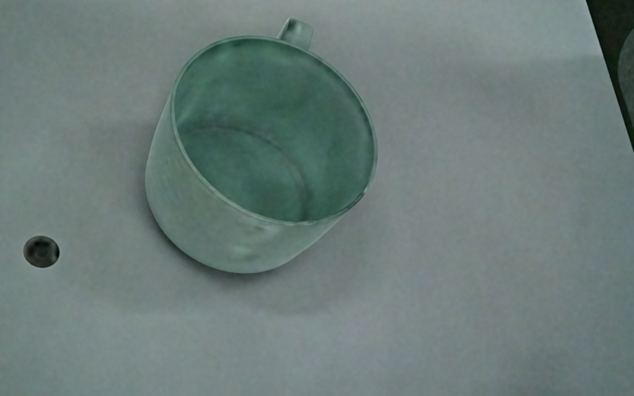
Seen from the camera, the green cup at column 251, row 108 lies at a depth of 26.3 inches.
Measured from the camera, the point at column 320, row 193 is 26.1 inches away.
In the depth comparison of the point at column 569, row 259 and the point at column 138, row 324, the closer one is the point at column 138, row 324.
By my estimate, the point at column 322, row 195 is 26.0 inches from the camera.
In camera coordinates, the point at column 236, row 309 has a depth of 24.5 inches.
